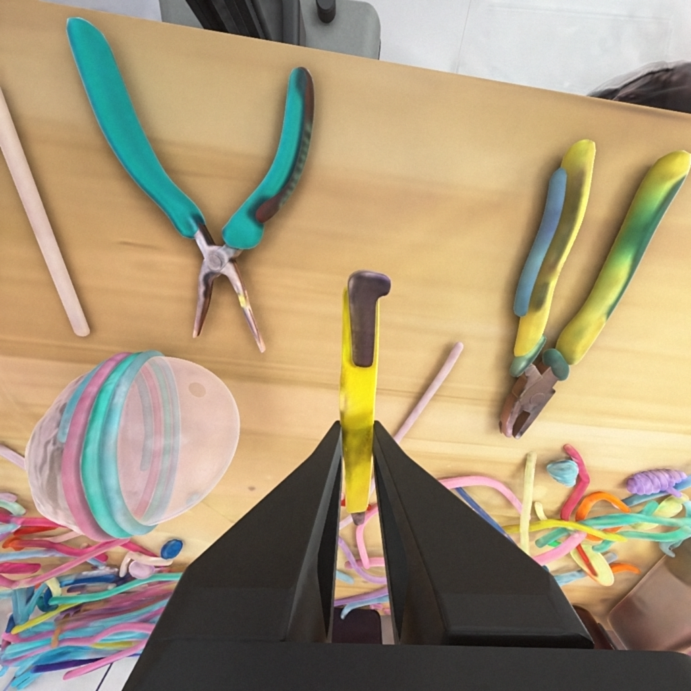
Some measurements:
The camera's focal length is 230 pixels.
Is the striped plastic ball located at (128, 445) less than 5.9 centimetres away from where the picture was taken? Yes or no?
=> no
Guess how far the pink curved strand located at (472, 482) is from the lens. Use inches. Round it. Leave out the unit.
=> 9
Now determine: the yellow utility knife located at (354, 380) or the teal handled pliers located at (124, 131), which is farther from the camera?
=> teal handled pliers
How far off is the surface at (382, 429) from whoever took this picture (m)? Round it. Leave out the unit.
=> 0.09
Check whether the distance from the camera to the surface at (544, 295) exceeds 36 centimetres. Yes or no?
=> no
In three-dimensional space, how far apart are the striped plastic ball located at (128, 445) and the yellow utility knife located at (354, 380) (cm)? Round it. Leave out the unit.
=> 11
